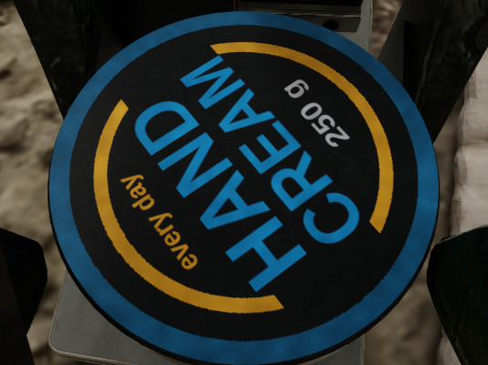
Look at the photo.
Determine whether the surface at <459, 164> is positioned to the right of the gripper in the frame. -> yes
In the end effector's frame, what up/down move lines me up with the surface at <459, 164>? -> down 41 millimetres
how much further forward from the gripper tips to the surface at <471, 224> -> 80 millimetres
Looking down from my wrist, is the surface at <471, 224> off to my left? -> no
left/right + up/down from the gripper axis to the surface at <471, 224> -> right 95 millimetres / down 55 millimetres
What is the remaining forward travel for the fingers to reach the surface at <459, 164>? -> 103 millimetres
